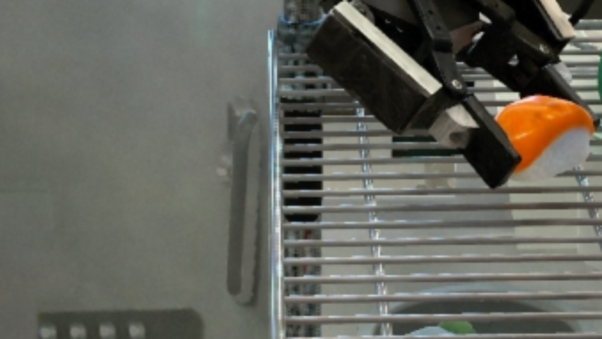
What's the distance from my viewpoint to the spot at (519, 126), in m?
Approx. 1.02 metres.
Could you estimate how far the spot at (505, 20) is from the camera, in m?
Approx. 1.06 metres.
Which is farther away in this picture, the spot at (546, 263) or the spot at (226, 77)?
The spot at (546, 263).
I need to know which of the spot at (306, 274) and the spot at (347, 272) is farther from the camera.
The spot at (347, 272).
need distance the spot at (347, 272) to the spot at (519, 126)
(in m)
Approx. 0.65 metres.
